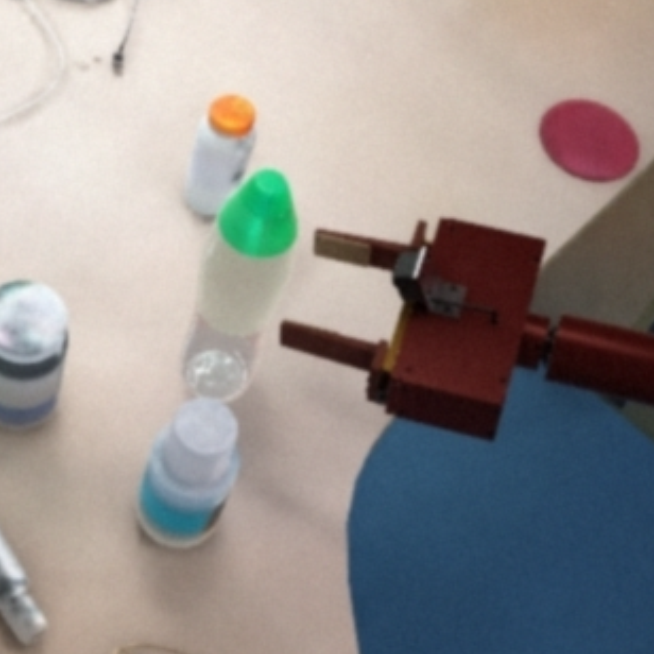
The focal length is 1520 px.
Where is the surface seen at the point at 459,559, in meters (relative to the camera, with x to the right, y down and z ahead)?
(0.170, 0.300, 1.962)

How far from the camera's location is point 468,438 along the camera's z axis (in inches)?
81.25

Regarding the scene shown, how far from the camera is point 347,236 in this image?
3.470 feet

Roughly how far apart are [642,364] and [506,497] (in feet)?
3.459

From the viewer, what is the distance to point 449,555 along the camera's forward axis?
1962 mm

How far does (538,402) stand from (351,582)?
1.308 feet

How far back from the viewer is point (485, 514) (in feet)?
6.583

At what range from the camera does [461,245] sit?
1.045 m

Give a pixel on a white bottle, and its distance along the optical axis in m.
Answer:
[215,166], 1.180 m

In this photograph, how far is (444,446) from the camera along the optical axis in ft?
6.719

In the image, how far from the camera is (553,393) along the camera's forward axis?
2.134 m

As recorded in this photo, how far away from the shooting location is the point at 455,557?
1963mm

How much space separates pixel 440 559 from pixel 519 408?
0.876ft

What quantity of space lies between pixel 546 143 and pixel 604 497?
0.826m

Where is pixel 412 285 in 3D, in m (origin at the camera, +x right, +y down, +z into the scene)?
(0.055, -0.026, 0.993)
